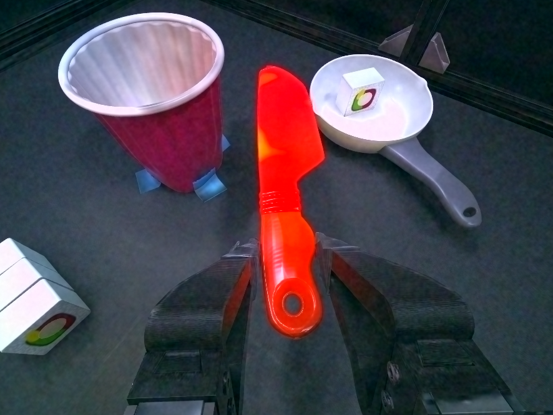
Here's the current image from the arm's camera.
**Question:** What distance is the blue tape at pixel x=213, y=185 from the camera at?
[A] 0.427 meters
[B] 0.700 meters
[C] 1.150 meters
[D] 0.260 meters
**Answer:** D

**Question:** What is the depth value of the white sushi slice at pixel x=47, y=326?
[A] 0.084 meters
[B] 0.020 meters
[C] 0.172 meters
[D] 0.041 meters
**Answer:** C

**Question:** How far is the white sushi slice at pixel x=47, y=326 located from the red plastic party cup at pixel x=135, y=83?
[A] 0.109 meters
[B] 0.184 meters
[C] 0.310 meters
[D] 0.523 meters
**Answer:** B

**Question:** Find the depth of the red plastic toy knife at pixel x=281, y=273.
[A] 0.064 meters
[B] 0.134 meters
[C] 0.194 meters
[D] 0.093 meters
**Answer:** B

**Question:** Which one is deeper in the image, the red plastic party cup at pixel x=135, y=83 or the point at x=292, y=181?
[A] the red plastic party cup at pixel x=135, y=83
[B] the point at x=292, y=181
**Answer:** A

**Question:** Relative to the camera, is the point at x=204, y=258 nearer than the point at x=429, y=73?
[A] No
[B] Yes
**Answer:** B

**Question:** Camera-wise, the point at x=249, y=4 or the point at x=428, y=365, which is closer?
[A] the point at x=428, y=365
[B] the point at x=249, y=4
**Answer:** A

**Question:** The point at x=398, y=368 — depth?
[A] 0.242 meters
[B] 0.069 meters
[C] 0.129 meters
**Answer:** B

